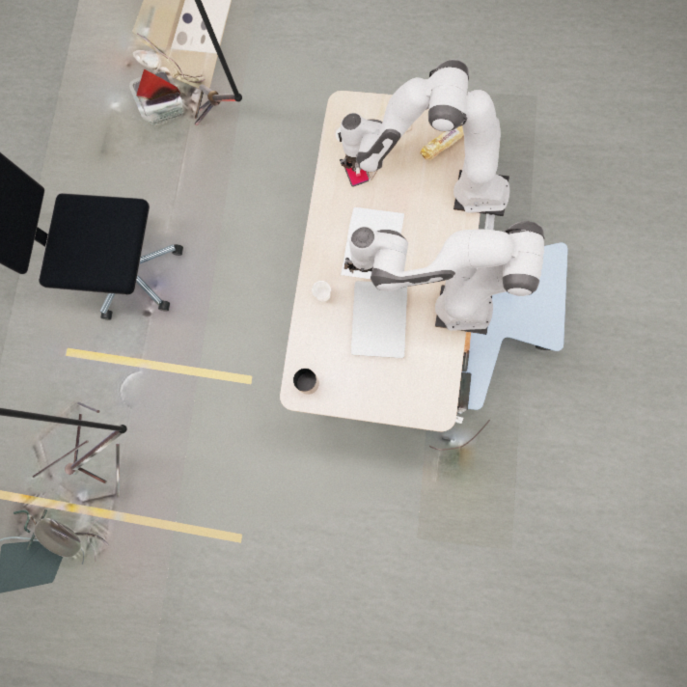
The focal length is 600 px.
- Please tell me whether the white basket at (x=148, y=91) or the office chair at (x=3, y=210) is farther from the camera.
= white basket
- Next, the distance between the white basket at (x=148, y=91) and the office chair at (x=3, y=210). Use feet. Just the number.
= 4.0
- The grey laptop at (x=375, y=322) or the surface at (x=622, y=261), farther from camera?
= surface at (x=622, y=261)
